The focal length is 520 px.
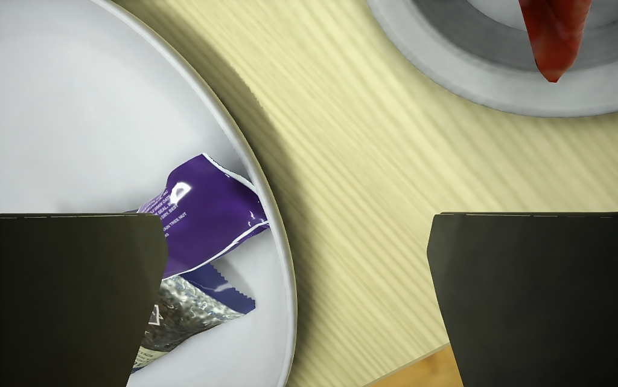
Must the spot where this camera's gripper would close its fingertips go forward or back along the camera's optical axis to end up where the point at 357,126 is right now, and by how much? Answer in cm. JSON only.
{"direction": "forward", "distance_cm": 8.0}

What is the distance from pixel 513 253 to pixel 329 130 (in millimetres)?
133

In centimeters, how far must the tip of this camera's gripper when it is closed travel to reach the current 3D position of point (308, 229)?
10.8

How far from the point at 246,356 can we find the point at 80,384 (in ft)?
0.634

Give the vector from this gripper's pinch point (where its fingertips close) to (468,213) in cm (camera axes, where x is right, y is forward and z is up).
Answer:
(2.9, -2.3, 0.5)

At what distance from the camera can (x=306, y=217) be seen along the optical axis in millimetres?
216

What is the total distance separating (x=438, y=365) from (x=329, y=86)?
1028mm

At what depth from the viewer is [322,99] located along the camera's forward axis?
0.633 ft

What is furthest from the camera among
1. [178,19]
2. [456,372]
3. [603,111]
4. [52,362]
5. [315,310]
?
[456,372]

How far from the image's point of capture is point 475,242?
3.22 inches

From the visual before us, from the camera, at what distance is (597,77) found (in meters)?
0.133

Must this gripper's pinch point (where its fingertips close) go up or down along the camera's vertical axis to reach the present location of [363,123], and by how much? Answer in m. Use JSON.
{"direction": "up", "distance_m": 0.033}

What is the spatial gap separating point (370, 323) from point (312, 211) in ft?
0.179

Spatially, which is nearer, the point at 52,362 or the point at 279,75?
the point at 52,362

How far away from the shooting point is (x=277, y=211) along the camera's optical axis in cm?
20.3

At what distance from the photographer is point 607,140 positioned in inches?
6.14

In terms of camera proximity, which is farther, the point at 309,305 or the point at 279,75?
the point at 309,305

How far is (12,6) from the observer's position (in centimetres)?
23.7

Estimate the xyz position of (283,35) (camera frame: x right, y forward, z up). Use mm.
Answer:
(-9, 190, 57)

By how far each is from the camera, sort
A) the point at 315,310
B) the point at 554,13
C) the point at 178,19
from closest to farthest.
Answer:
1. the point at 554,13
2. the point at 178,19
3. the point at 315,310

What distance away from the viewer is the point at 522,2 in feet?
0.315

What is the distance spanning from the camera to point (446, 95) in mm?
172

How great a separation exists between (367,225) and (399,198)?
0.060ft

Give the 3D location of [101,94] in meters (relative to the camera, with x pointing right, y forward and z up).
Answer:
(-0.094, 0.237, 0.045)

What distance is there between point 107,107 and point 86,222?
0.595ft

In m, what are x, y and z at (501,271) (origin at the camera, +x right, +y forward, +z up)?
(0.027, 0.072, -0.011)

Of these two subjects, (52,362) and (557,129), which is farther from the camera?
(557,129)
